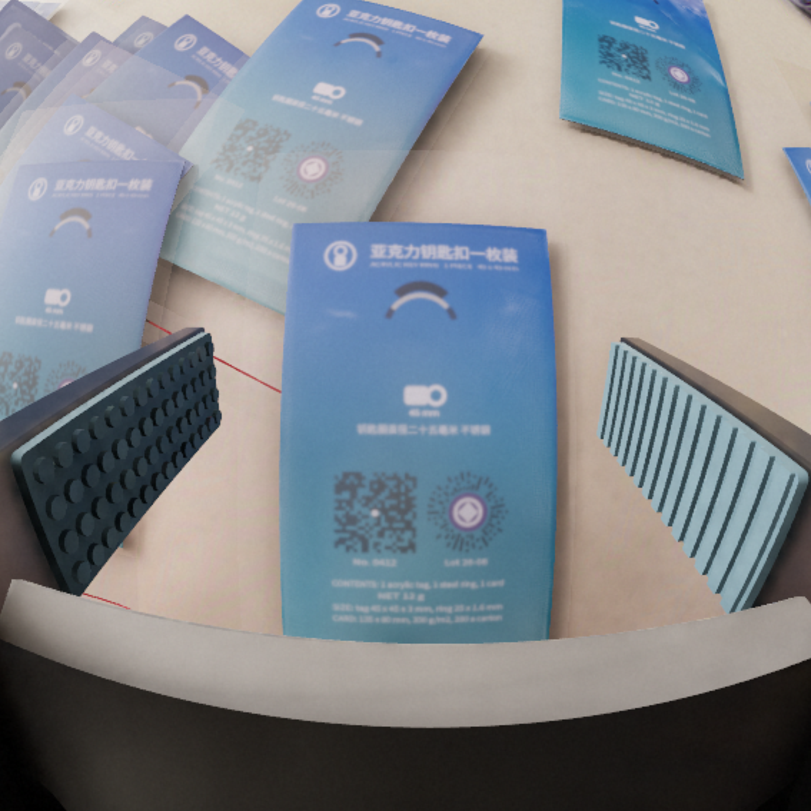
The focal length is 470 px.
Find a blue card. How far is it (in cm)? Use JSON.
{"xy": [432, 452], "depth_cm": 13.1}
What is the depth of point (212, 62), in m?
0.146
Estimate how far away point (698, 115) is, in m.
0.143
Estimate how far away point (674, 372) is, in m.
0.073
